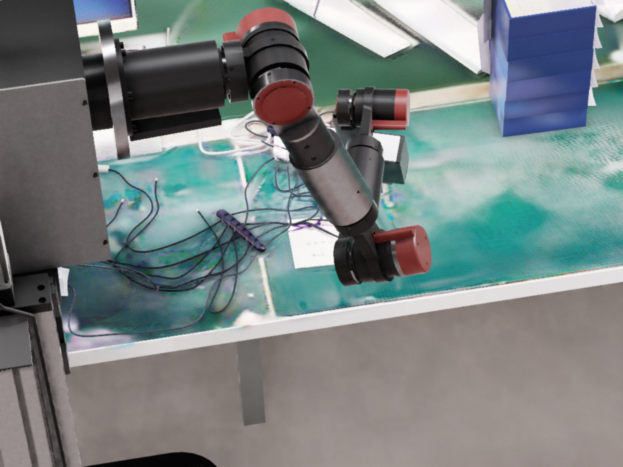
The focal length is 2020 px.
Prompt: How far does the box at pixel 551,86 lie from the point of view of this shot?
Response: The box at pixel 551,86 appears at a camera distance of 3.10m.

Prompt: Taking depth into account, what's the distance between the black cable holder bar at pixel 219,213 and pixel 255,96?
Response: The vector from the black cable holder bar at pixel 219,213 to pixel 255,96 has a length of 0.72m.

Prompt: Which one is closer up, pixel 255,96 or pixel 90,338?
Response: Of pixel 255,96 and pixel 90,338, nearest the camera position is pixel 255,96.

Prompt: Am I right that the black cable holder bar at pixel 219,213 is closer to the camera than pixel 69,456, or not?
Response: nope

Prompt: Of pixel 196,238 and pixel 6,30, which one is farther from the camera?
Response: Between pixel 6,30 and pixel 196,238, the more distant from the lens is pixel 196,238.

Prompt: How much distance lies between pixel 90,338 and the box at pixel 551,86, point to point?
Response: As the crow flies, pixel 90,338 to the box at pixel 551,86 is 0.81m.

